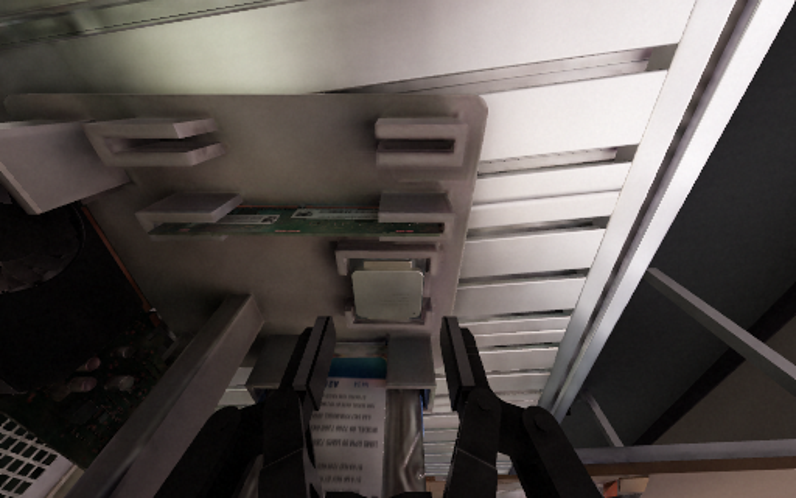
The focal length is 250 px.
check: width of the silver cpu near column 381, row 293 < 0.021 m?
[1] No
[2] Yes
1
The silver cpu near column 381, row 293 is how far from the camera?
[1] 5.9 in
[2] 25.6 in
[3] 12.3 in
1
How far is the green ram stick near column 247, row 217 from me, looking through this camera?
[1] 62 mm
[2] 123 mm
2
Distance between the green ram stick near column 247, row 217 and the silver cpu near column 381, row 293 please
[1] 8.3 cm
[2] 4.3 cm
1
